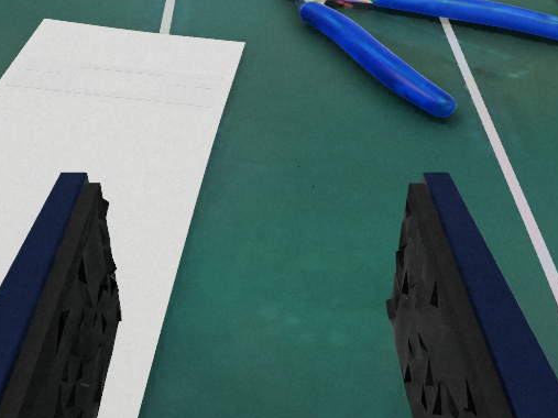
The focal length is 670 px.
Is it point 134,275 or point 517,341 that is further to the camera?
point 134,275

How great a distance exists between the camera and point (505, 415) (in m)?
0.062

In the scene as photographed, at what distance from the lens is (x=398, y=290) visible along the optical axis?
10.0 centimetres

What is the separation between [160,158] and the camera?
0.765 ft

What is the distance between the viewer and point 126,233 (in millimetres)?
207

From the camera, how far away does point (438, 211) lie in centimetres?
8.7

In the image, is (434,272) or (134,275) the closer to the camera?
(434,272)

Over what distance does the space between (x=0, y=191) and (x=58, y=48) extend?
9.1cm

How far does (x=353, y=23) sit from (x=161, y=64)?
8.4cm

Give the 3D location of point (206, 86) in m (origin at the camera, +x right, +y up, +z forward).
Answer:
(-0.029, 0.049, 0.265)

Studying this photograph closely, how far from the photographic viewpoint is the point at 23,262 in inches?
3.02

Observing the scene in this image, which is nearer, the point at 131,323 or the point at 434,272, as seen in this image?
the point at 434,272

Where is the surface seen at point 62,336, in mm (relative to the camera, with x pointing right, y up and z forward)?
(-24, -14, 74)

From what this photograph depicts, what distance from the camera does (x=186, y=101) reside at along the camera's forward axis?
0.843 feet

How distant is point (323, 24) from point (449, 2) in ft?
0.195

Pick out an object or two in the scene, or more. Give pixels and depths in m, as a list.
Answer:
- white rectangular sheet (41, 80): 0.266 m
- blue handled side cutters (378, 61): 0.267 m

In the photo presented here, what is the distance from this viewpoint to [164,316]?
0.185 metres
